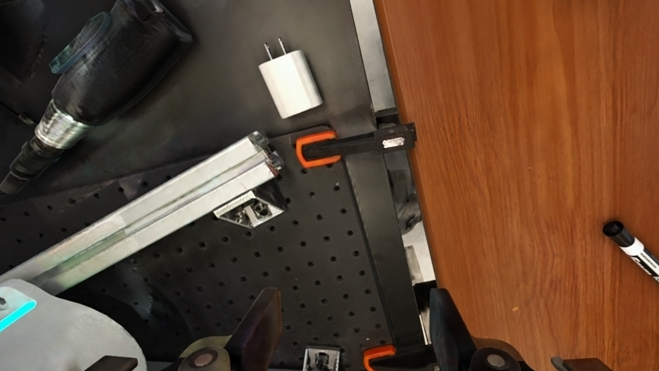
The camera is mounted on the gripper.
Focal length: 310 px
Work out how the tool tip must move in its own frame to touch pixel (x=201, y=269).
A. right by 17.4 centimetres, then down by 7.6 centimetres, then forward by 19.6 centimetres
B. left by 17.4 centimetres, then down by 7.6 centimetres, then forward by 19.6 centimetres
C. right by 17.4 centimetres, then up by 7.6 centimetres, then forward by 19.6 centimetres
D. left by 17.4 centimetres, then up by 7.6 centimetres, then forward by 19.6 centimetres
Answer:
B.
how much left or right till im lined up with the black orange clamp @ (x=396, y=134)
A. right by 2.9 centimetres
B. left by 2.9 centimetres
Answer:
A.
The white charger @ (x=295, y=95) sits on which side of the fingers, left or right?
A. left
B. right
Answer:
A.
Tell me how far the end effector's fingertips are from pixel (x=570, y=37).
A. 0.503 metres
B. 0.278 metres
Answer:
B.
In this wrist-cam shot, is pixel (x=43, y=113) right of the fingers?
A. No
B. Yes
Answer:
A.
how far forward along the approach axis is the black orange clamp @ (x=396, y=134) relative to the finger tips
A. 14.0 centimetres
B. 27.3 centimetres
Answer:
A.
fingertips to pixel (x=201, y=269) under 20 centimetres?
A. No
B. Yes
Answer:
A.
